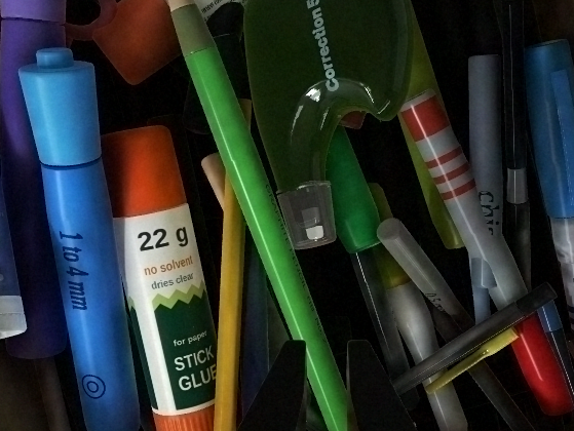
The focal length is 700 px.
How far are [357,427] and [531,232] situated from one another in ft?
0.458

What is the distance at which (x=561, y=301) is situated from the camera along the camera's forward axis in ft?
0.758

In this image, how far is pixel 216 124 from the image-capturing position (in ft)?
0.614

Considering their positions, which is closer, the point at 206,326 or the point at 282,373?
the point at 282,373

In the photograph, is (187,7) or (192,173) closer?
(187,7)

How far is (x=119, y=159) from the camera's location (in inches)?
7.65

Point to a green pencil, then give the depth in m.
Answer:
(273,232), 0.192 m

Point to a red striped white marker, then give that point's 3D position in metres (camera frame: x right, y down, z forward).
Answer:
(454, 170), at (0.050, -0.013, 0.207)

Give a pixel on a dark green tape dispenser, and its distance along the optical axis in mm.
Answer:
(326, 70), 187 mm

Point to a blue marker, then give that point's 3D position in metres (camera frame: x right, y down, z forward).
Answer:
[88, 214], at (-0.052, 0.000, 0.187)

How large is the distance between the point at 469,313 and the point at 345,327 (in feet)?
0.148

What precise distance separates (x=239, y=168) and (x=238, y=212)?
15 mm

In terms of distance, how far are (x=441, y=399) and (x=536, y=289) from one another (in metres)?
0.048

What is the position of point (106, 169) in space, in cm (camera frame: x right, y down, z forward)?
(-5.0, -1.3, 19.7)

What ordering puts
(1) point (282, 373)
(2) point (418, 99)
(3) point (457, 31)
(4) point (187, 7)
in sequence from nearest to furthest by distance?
(1) point (282, 373) → (4) point (187, 7) → (2) point (418, 99) → (3) point (457, 31)

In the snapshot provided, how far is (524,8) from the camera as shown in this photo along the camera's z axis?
199 mm

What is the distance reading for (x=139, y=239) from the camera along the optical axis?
196 mm

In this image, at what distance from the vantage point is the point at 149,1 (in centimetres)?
20.6

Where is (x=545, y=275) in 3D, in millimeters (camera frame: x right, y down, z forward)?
(88, 20, 231)

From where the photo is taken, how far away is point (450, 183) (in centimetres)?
20.8

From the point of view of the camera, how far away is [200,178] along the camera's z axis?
24.5cm
